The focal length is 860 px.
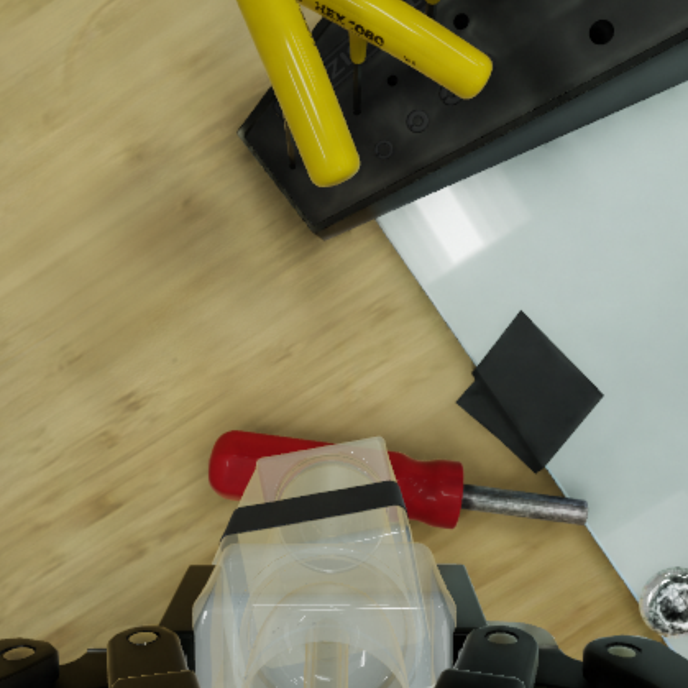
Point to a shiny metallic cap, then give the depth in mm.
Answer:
(665, 598), 360 mm

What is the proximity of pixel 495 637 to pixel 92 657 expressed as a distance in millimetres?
68

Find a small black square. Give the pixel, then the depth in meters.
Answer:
(531, 408), 0.359 meters

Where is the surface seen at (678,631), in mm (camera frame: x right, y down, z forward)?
(141, 121, 360)

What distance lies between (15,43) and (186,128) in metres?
0.079

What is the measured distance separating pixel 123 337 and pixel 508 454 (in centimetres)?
17.1

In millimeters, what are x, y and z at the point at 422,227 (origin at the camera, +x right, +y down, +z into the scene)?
(33, -48, 357)

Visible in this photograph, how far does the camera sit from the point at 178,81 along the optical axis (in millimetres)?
360

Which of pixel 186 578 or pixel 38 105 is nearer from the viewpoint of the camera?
pixel 186 578

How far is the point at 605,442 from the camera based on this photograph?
360 millimetres

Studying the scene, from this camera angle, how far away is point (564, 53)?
0.321m

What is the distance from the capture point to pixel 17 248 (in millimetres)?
365

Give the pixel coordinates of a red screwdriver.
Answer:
(444, 486)

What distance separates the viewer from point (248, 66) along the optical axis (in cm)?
35.9

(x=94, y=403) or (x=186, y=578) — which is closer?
(x=186, y=578)

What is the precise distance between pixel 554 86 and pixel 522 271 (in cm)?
7.5

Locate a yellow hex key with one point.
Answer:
(309,120)

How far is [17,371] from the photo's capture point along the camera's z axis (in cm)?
36.7

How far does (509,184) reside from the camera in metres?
0.355

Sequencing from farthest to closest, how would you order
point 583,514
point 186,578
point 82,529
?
point 82,529 → point 583,514 → point 186,578

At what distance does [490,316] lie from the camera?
1.175 ft
